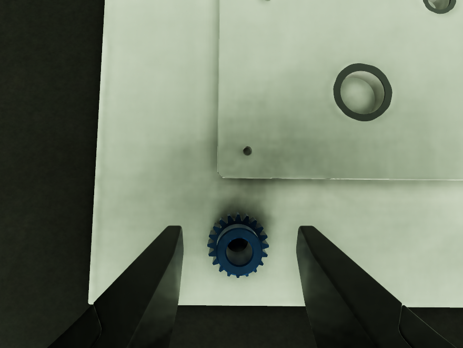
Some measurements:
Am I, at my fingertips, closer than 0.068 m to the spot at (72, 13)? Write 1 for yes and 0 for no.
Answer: 0
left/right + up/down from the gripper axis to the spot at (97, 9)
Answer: left: 0.061 m, then up: 0.062 m
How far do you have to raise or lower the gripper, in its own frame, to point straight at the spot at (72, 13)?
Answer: up: 0.060 m
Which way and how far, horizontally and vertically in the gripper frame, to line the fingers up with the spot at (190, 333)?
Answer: left: 0.018 m, then down: 0.053 m
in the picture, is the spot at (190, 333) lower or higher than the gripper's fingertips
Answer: lower
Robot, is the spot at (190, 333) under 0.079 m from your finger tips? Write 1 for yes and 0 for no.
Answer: 1
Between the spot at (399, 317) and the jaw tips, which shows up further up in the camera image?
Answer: the jaw tips
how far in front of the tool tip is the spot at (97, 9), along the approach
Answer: about 0.077 m
